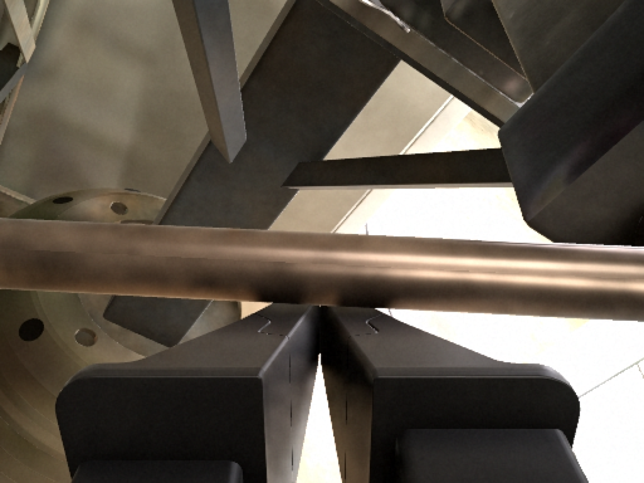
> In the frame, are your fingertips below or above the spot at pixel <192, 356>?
Above
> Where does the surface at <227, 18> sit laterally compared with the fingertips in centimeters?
Left 7.1 cm
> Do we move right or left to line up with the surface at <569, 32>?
Right
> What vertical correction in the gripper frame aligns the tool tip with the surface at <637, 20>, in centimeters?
Up 6.8 cm
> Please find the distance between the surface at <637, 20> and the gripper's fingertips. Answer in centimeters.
9.8 cm
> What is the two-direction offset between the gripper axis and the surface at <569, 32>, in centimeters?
Right 6.9 cm; up 6.2 cm
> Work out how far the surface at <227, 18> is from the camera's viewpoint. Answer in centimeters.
44.9 cm
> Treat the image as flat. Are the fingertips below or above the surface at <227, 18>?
Below
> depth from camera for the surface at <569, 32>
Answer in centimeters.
16.6 cm
